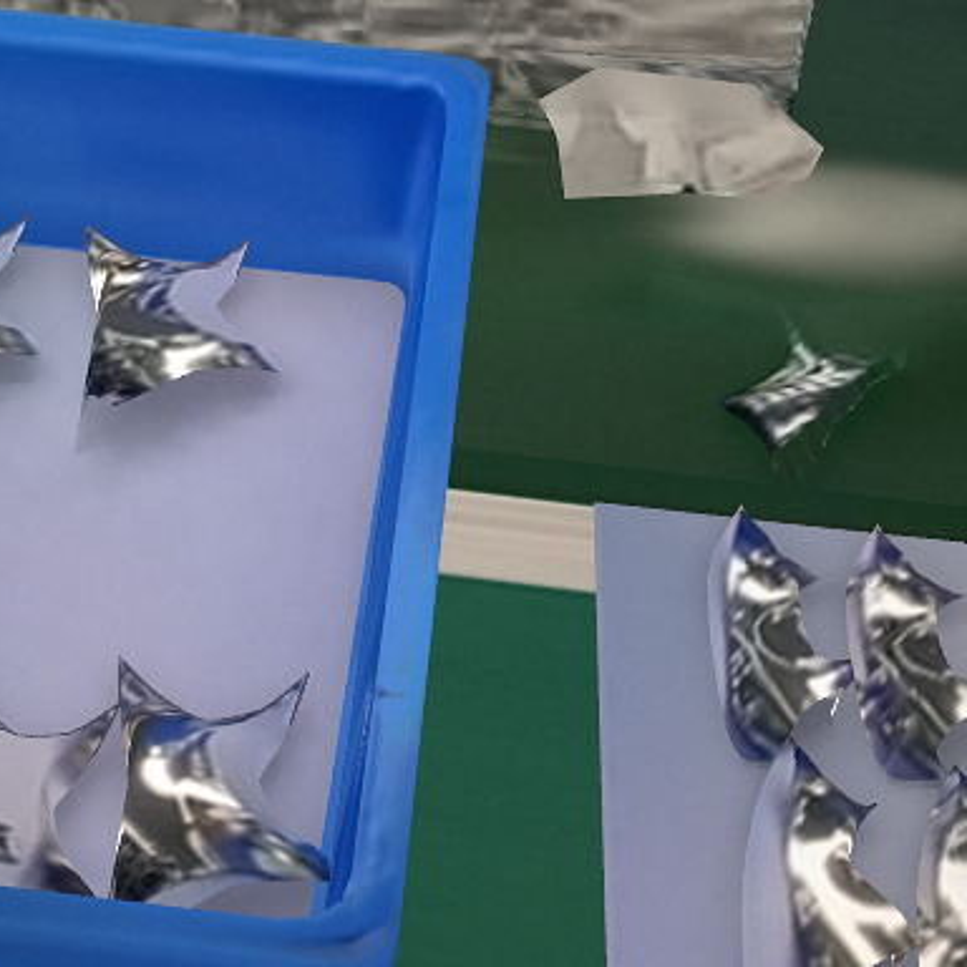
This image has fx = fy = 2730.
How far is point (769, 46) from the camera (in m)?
1.234
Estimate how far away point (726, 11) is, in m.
1.222
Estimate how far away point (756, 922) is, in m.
0.818
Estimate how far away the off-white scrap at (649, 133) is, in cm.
125.5
